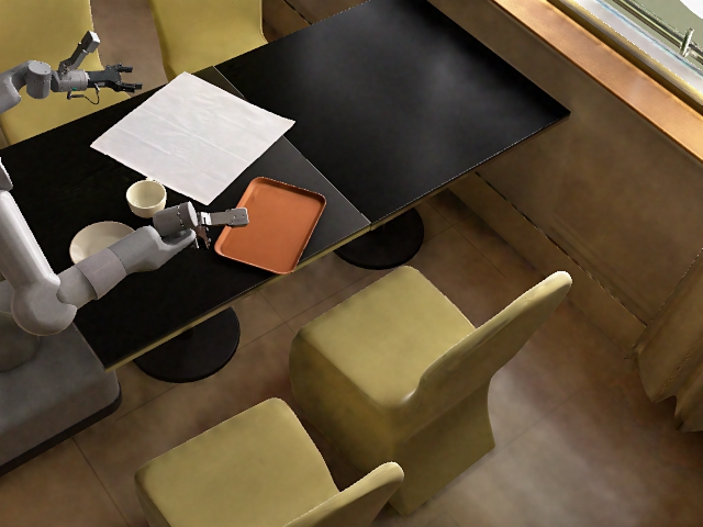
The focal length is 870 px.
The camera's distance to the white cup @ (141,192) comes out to 2.34 meters.
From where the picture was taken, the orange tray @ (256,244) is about 2.30 meters away.
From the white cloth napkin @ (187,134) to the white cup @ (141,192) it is 0.29 meters.
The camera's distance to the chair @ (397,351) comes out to 2.46 meters.
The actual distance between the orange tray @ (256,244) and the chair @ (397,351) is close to 0.51 meters.
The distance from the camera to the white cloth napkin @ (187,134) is 2.54 meters.
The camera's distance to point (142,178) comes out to 2.42 meters.
